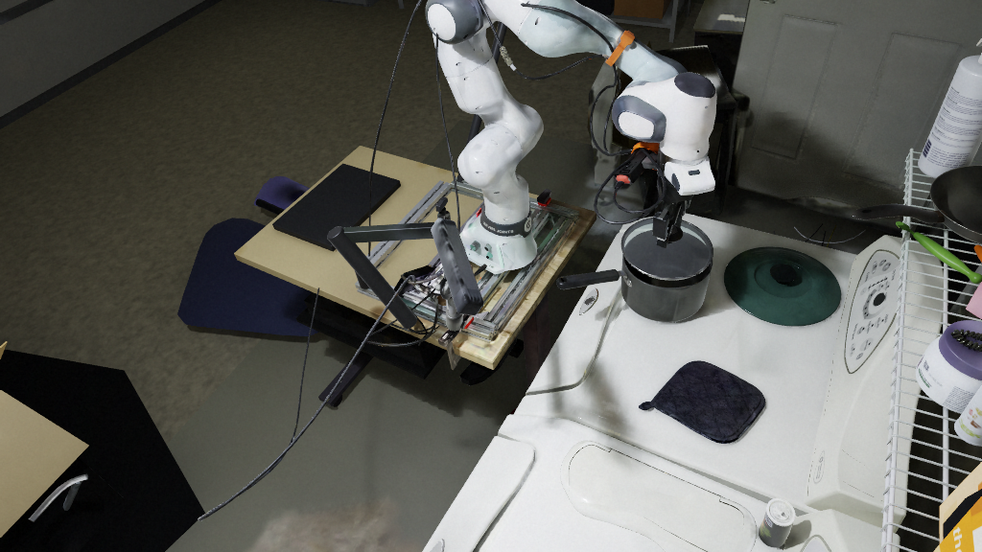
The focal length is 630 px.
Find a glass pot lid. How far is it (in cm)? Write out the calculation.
Position in the image: (690, 246)
Opposite edges: (621, 246), (713, 252)
Span in pixels = √((713 - 621)² + (252 - 246)²) = 92 px
Real span ≈ 18.8 cm
Depth = focal length · real span / span in pixels = 630 · 18.8 / 92 = 128.7 cm
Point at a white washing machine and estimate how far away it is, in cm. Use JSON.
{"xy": [465, 509], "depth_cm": 118.1}
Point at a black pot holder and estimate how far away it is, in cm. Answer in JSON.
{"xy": [729, 408], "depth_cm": 121.0}
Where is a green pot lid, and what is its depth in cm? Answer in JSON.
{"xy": [803, 282], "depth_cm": 141.1}
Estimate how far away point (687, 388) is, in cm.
125.0
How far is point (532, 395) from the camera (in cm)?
136.6
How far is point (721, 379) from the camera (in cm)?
125.7
